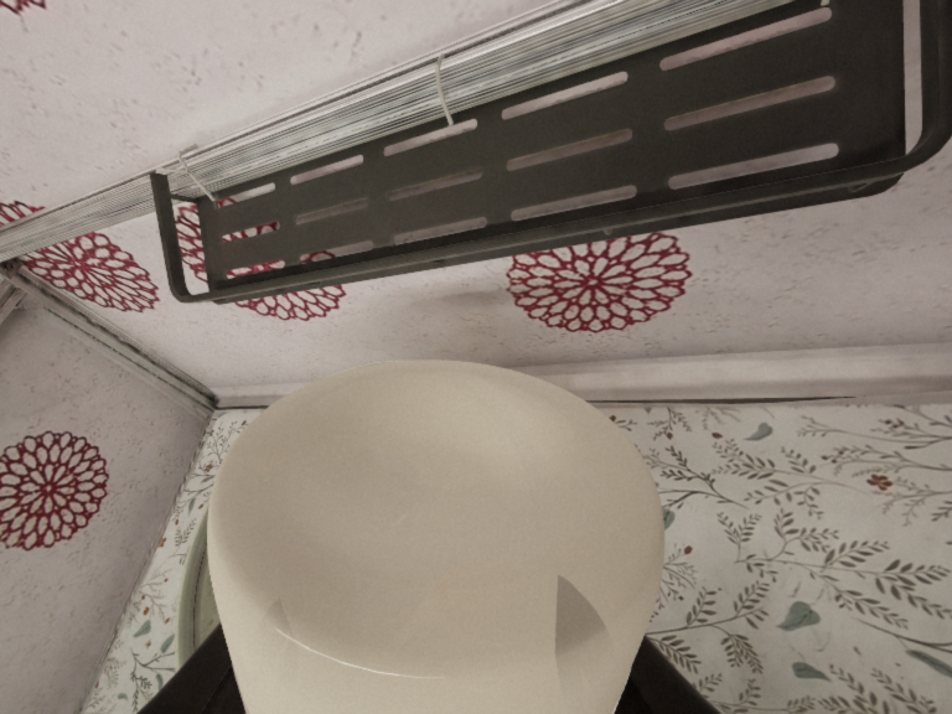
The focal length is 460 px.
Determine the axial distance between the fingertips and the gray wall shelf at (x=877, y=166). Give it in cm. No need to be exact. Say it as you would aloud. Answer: fourteen centimetres
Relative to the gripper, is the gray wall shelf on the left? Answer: no
